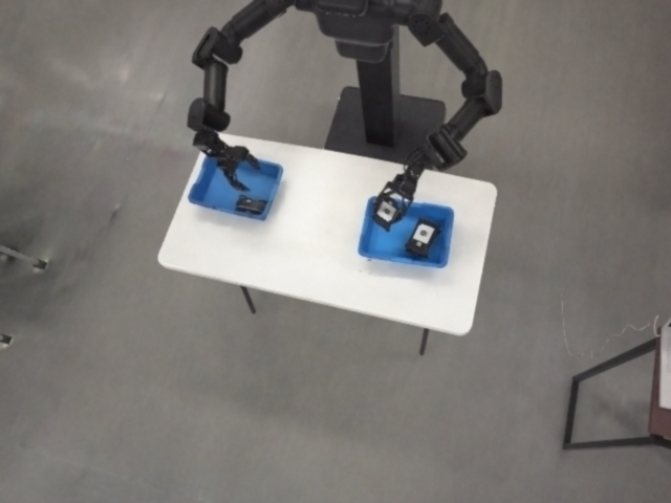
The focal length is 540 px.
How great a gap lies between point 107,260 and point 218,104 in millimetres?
1537

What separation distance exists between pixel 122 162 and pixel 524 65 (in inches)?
94.81

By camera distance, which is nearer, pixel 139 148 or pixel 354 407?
pixel 354 407

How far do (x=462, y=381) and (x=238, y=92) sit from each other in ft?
6.904

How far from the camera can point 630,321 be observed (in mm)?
2510

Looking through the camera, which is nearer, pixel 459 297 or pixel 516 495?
pixel 459 297

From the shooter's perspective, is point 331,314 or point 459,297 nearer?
point 459,297

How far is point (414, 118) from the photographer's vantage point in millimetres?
2765

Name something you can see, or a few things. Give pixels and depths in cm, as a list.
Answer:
- black packet [421, 238]: 191.5 cm

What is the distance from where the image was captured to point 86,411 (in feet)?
8.792

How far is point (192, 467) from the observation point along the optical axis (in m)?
2.521

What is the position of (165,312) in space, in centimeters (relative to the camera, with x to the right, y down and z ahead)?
(-87.3, 31.5, 281.6)

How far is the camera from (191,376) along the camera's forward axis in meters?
2.677

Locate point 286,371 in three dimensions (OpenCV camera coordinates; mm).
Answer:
(-235, 582, 2628)

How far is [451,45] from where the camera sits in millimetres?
1675

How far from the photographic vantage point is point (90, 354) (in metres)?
2.783

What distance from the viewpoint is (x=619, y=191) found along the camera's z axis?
275.3cm

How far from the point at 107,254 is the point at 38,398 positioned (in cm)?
78.9
